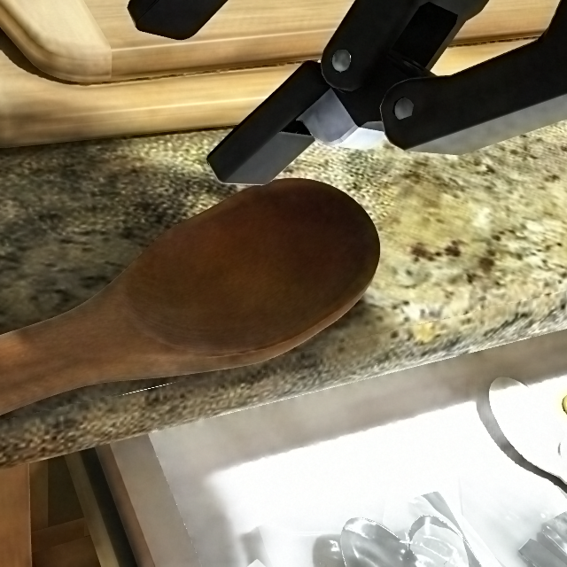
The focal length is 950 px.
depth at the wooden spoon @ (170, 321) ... 32.2 centimeters
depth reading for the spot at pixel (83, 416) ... 31.1 centimeters
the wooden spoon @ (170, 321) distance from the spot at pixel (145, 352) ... 2.5 centimeters
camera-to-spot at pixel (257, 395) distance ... 34.3 centimeters
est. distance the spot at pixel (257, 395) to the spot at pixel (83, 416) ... 6.4 centimeters
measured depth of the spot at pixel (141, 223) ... 37.0 centimeters
